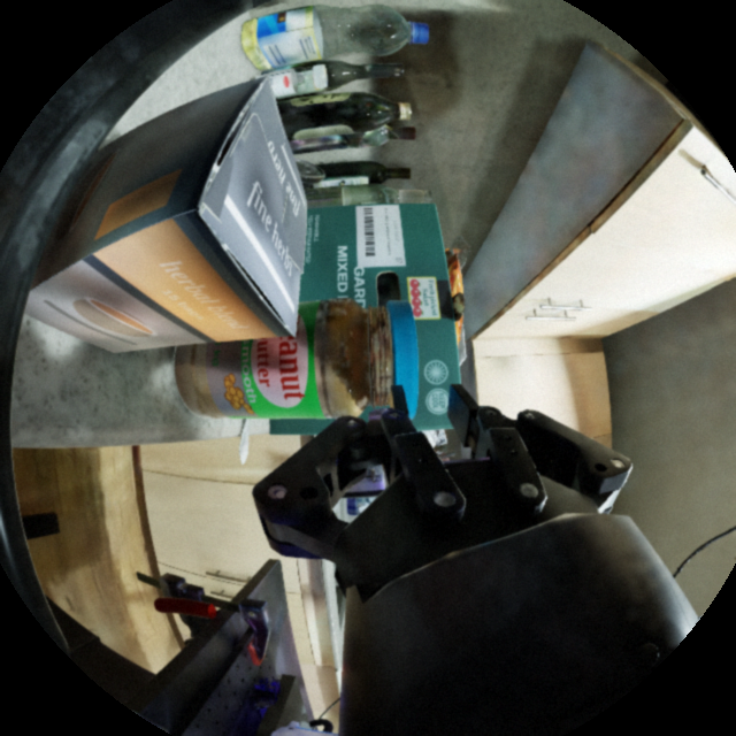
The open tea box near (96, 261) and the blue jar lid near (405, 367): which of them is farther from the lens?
blue jar lid
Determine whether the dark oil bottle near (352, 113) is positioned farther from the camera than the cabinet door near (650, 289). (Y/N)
N
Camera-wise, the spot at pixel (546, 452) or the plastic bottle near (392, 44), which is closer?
spot at pixel (546, 452)
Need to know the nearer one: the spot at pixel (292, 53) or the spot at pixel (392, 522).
spot at pixel (392, 522)
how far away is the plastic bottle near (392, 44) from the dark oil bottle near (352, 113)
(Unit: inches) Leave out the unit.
5.6
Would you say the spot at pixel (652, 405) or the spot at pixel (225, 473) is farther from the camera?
spot at pixel (652, 405)
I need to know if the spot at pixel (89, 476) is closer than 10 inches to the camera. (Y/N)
N
